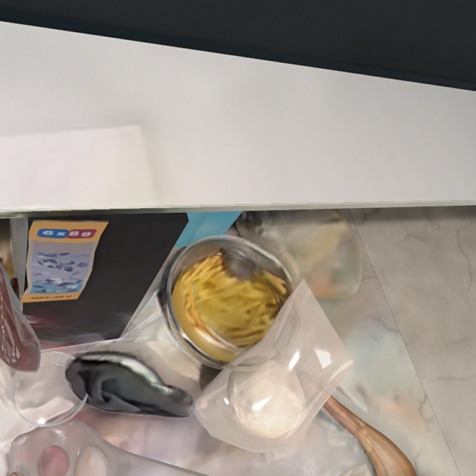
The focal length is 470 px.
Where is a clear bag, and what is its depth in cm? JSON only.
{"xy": [274, 400], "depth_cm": 56.2}
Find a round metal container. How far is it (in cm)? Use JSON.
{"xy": [271, 265], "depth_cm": 71.2}
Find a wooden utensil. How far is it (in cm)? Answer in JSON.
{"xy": [380, 455], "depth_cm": 65.8}
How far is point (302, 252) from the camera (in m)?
0.755
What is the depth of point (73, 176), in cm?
35.2
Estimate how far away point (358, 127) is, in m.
0.527
